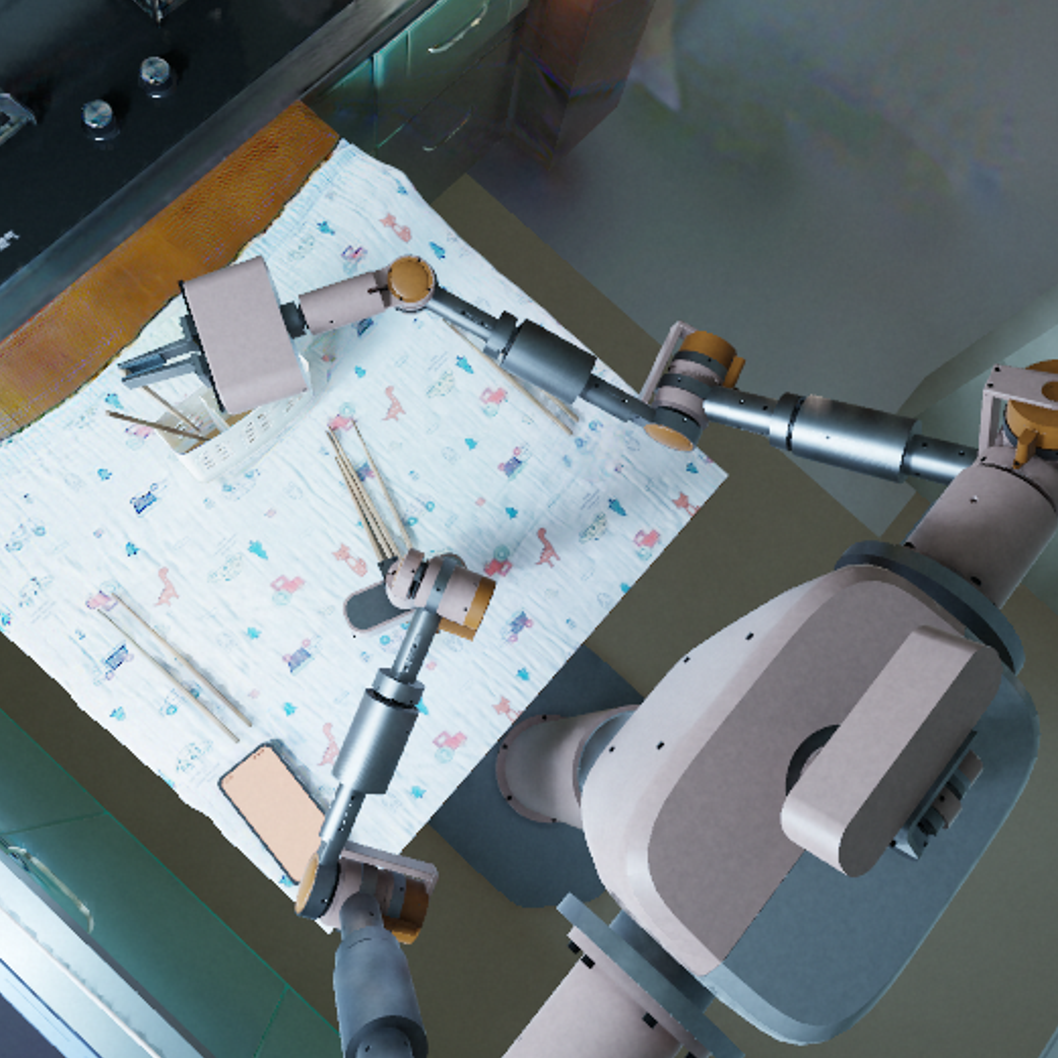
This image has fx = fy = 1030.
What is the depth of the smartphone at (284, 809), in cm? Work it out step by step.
Real size: about 8.1 cm
Endpoints: (254, 833), (309, 790)
Apparent size = sqrt((309 - 254)^2 + (833 - 790)^2) = 70 px
Distance = focal length * real size / apparent size = 1030 * 8.1 / 70 = 119.2 cm
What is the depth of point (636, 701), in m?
2.137
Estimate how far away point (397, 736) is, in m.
1.017
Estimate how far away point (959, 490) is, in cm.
88.1
